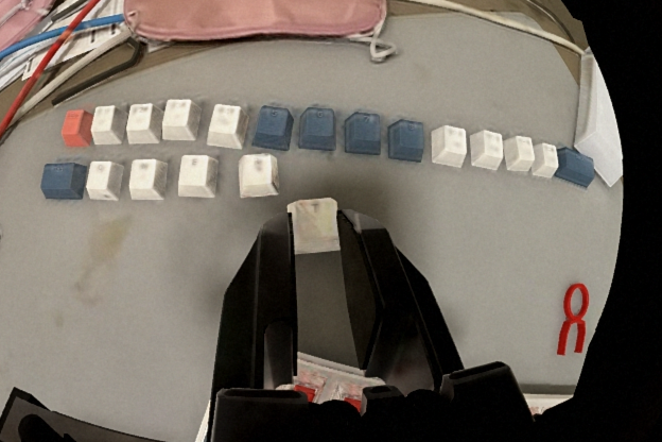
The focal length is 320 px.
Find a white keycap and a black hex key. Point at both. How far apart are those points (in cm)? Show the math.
White keycap: pixel (266, 182), depth ≈ 13.9 cm
Black hex key: pixel (103, 77), depth ≈ 15.8 cm
Gap across the image ≈ 11.9 cm
Depth gap = 15.8 - 13.9 = 1.9 cm
Straight-line distance = √(gap across the image² + depth gap²) = √(11.9² + 1.9²) = 12.1 cm
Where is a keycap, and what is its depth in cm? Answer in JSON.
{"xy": [178, 129], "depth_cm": 14.5}
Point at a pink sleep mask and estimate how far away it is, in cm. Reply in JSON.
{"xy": [262, 0], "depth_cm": 16.8}
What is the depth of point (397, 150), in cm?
14.9
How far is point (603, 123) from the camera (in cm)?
15.2
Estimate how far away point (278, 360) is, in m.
0.062
